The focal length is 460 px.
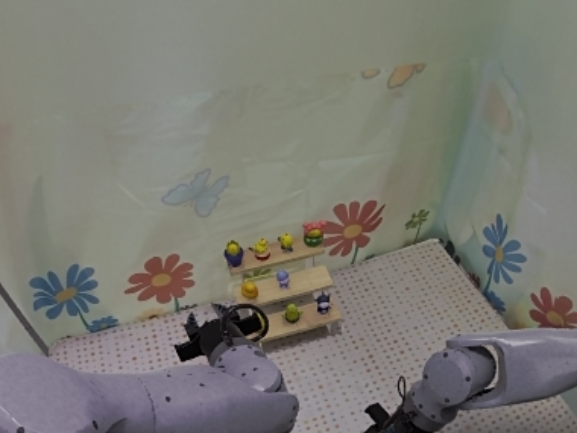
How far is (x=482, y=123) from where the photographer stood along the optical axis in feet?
3.05

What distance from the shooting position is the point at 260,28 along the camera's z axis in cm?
63.5

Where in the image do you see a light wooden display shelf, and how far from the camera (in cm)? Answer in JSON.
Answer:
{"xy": [307, 286], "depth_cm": 94.7}

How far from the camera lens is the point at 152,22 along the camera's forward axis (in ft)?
1.90

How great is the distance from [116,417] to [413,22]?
0.70 metres

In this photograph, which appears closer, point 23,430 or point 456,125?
point 23,430

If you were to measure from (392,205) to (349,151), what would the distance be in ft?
0.75

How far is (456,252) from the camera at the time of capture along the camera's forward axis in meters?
1.16

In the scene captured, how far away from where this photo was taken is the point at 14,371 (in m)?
0.31

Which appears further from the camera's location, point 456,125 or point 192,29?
point 456,125

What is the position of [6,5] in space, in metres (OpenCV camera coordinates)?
(-0.381, -0.257, 0.490)

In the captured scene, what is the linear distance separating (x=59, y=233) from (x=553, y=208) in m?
0.90

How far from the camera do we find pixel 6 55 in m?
0.53

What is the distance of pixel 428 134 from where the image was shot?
912 mm

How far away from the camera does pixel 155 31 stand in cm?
58.9

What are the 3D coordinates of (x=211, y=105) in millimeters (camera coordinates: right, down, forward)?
(-120, -167, 694)

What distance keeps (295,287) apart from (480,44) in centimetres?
61.1

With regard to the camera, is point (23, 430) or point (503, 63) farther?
point (503, 63)
